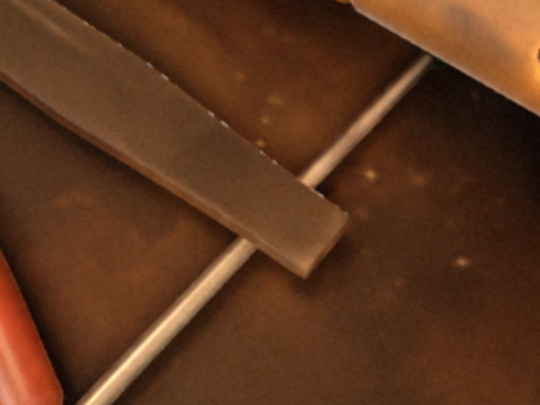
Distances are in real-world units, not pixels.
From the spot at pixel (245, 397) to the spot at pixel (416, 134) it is 8.3cm.
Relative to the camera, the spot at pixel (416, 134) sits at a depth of 20.8cm.
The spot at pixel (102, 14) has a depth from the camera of 21.6cm.
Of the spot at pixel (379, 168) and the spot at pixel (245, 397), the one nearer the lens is the spot at pixel (245, 397).
